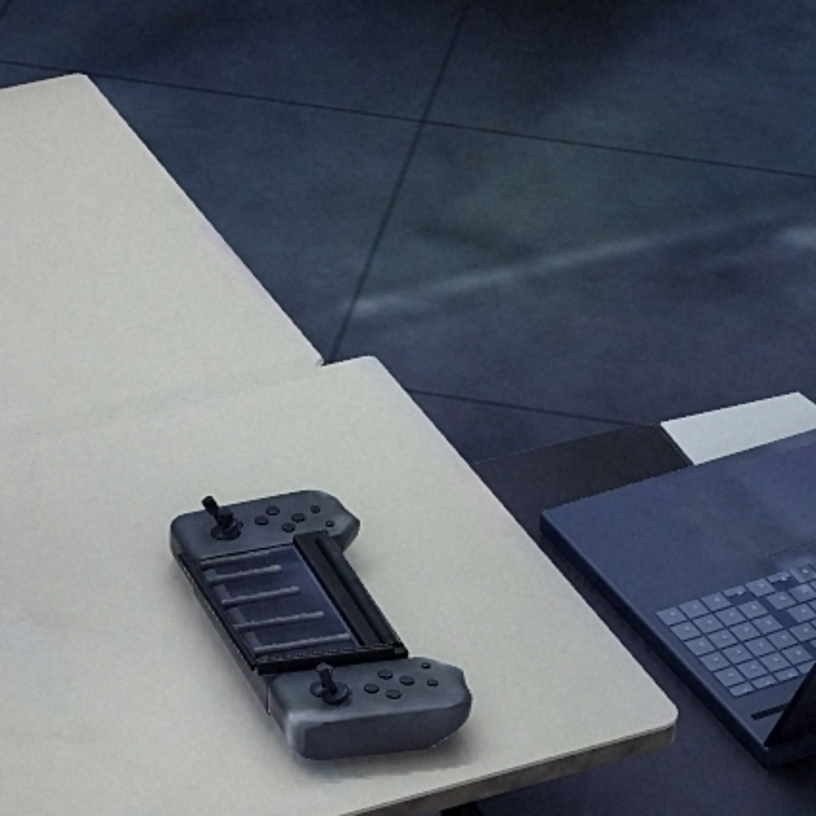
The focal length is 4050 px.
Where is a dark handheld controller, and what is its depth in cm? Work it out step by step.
Location: (280, 585)
Opposite edges: (243, 674), (366, 590)
Apparent span = √((366 - 243)² + (674 - 590)²) = 149 px
Actual span ≈ 8.9 cm
Distance from the camera = focal length × actual span / apparent span = 4050 × 8.9 / 149 = 241.9 cm
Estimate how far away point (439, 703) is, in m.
2.325
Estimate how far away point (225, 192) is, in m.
4.264
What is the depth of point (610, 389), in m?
3.993
